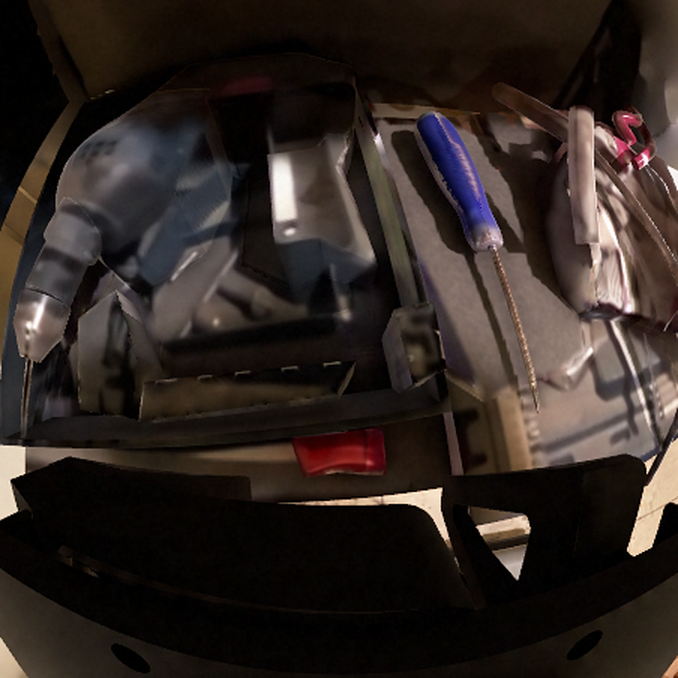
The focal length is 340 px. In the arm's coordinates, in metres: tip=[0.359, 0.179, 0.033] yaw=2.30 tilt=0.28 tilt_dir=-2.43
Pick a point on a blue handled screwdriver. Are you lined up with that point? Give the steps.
Blue handled screwdriver: pixel (458, 161)
Going straight down, the gripper lands at: (344, 476)
Gap right in the image ≈ 0.069 m
Gap up in the image ≈ 0.177 m
Image right, in the arm's axes = (cos(yaw), sin(yaw)) = (cos(2.30), sin(2.30)) = (-0.666, 0.746)
Image up, in the arm's axes = (-sin(yaw), cos(yaw)) = (-0.746, -0.666)
Move = gap right × image right + gap up × image up = 0.069 × (-0.666, 0.746) + 0.177 × (-0.746, -0.666) = (-0.178, -0.066) m
Target = tip + move = (0.359, 0.179) + (-0.178, -0.066) = (0.181, 0.113) m
Length of the move = √((-0.178)² + (-0.066)²) = 0.190 m
Lined up (within 0.02 m)? 0.190 ≥ 0.02, so no
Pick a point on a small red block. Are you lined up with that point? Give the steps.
Small red block: pixel (357, 453)
Going straight down, the gripper lands at: (344, 476)
Gap right in the image ≈ 0.007 m
Gap up in the image ≈ 0.015 m
Image right, in the arm's axes = (cos(yaw), sin(yaw)) = (cos(2.30), sin(2.30)) = (-0.666, 0.746)
Image up, in the arm's axes = (-sin(yaw), cos(yaw)) = (-0.746, -0.666)
Move = gap right × image right + gap up × image up = 0.007 × (-0.666, 0.746) + 0.015 × (-0.746, -0.666) = (-0.016, -0.005) m
Target = tip + move = (0.359, 0.179) + (-0.016, -0.005) = (0.343, 0.174) m
Length of the move = √((-0.016)² + (-0.005)²) = 0.017 m
Lined up (within 0.02 m)? 0.017 < 0.02, so yes
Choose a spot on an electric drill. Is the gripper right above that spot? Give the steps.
Electric drill: pixel (122, 215)
Going straight down, the gripper lands at: (344, 476)
Gap right in the image ≈ -0.131 m
Gap up in the image ≈ 0.139 m
Image right, in the arm's axes = (cos(yaw), sin(yaw)) = (cos(2.30), sin(2.30)) = (-0.666, 0.746)
Image up, in the arm's axes = (-sin(yaw), cos(yaw)) = (-0.746, -0.666)
Move = gap right × image right + gap up × image up = -0.131 × (-0.666, 0.746) + 0.139 × (-0.746, -0.666) = (-0.016, -0.190) m
Target = tip + move = (0.359, 0.179) + (-0.016, -0.190) = (0.343, -0.011) m
Length of the move = √((-0.016)² + (-0.190)²) = 0.191 m
Lined up (within 0.02 m)? 0.191 ≥ 0.02, so no
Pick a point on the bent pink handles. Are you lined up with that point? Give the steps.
Bent pink handles: pixel (626, 132)
Going straight down, the gripper lands at: (344, 476)
Gap right in the image ≈ 0.185 m
Gap up in the image ≈ 0.190 m
Image right, in the arm's axes = (cos(yaw), sin(yaw)) = (cos(2.30), sin(2.30)) = (-0.666, 0.746)
Image up, in the arm's axes = (-sin(yaw), cos(yaw)) = (-0.746, -0.666)
Move = gap right × image right + gap up × image up = 0.185 × (-0.666, 0.746) + 0.190 × (-0.746, -0.666) = (-0.265, 0.011) m
Target = tip + move = (0.359, 0.179) + (-0.265, 0.011) = (0.094, 0.190) m
Length of the move = √((-0.265)² + 0.011²) = 0.265 m
Lined up (within 0.02 m)? 0.265 ≥ 0.02, so no
